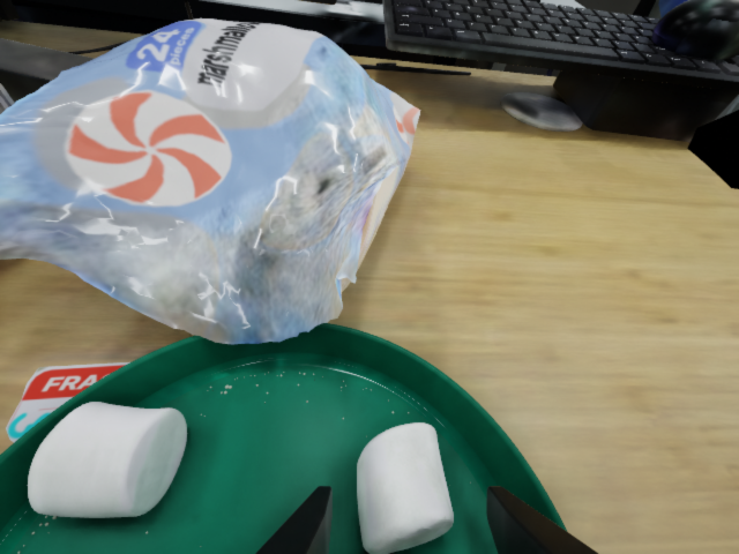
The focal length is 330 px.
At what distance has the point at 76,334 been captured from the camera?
14.7 centimetres

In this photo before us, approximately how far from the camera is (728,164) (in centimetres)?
1.2

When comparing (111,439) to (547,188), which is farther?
(547,188)

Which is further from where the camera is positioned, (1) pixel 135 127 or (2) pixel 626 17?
(2) pixel 626 17

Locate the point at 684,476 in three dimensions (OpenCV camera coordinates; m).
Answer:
(0.130, 0.082, 0.136)

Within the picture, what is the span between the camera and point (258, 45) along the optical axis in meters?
0.142

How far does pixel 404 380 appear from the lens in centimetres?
13.9

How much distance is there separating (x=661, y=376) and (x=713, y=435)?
2.8 centimetres

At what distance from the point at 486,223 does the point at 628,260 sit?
9.4 centimetres

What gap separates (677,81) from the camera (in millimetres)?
280

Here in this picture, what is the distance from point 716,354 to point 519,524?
0.588ft

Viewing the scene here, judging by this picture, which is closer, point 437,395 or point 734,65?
point 437,395

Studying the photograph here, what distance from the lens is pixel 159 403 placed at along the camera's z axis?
0.129 metres

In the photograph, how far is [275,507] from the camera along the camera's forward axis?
11.1 cm

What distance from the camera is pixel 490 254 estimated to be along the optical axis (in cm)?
20.6

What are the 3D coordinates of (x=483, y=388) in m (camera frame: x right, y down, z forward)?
(0.052, 0.051, 0.151)

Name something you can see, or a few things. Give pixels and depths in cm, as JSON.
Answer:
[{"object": "marshmallow bag", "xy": [161, 206], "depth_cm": 12.5}]

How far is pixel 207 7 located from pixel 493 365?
0.805 m
